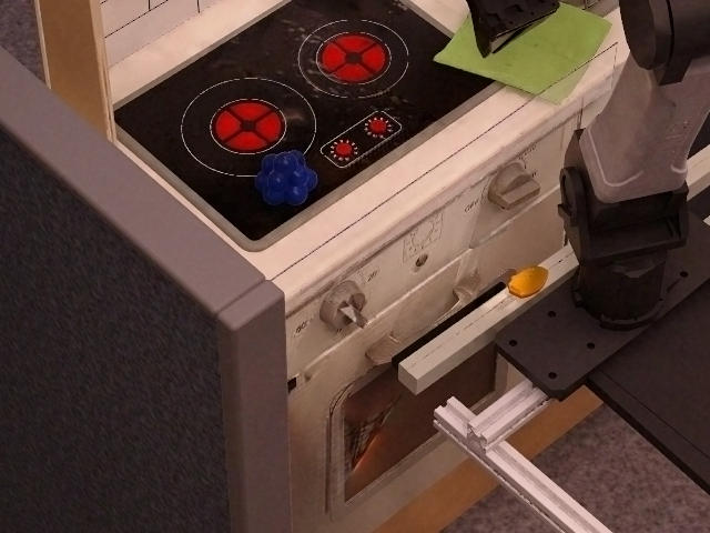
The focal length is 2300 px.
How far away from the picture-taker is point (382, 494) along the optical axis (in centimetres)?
206.3

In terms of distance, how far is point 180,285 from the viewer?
56.33 inches

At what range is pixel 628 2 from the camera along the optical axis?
1.39 m

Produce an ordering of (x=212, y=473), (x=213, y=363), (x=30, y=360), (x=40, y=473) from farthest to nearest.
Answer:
(x=40, y=473), (x=30, y=360), (x=212, y=473), (x=213, y=363)

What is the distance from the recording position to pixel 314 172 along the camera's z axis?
178.0 centimetres

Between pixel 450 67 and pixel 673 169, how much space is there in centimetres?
35.6

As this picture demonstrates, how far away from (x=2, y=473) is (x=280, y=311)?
0.60m

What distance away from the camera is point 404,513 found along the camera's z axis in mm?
2262

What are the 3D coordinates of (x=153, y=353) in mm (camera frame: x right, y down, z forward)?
(-135, 58, 1534)

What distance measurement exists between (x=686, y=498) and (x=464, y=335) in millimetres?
754

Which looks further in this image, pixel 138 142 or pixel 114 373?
pixel 138 142

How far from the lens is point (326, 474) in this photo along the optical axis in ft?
6.43

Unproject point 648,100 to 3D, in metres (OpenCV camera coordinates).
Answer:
(0.186, -0.105, 1.458)

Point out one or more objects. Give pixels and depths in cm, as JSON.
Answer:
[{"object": "blue berry", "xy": [284, 172], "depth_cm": 175.7}, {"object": "oven knob", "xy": [338, 310], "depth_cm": 178.3}]

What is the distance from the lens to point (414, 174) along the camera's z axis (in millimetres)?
1803

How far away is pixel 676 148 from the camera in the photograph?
4.990ft

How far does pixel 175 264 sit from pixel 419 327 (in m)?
0.51
